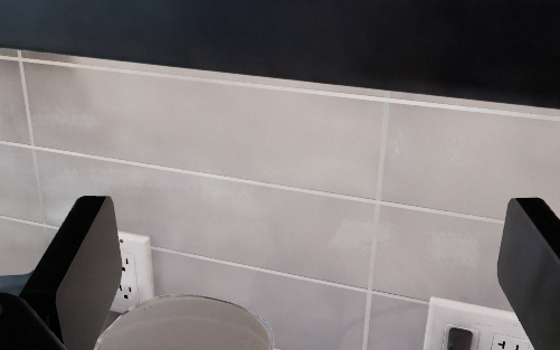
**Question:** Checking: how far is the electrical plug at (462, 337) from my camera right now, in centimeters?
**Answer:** The depth is 59.8 centimeters.

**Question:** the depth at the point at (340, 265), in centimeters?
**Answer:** That's 63.9 centimeters.

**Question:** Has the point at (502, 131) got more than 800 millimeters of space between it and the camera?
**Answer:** No

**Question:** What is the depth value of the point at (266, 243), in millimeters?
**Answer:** About 658 millimeters from the camera.

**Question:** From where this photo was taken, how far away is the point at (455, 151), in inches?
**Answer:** 21.9 inches, roughly.

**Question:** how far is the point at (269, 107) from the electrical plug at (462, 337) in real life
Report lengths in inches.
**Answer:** I'd say 11.5 inches.

